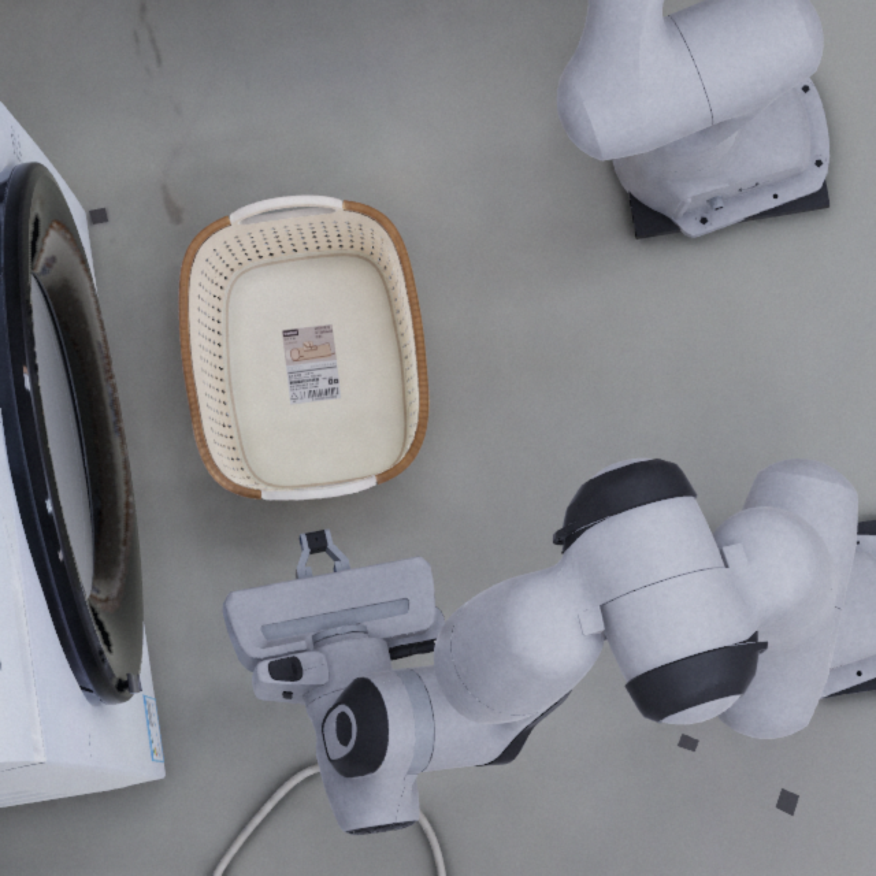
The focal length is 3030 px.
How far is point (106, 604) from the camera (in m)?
2.73
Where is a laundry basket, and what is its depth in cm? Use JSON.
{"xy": [330, 331], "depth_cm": 315.2}
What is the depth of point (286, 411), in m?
3.15
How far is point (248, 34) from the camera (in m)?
3.21
